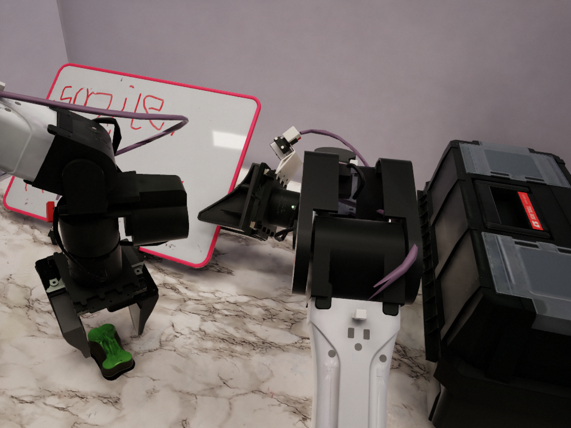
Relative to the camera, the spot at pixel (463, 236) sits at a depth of 21.6 inches.
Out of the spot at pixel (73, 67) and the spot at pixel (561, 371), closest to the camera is the spot at pixel (561, 371).
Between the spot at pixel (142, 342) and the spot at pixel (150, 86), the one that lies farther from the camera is the spot at pixel (150, 86).
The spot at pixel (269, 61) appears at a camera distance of 36.7 inches.
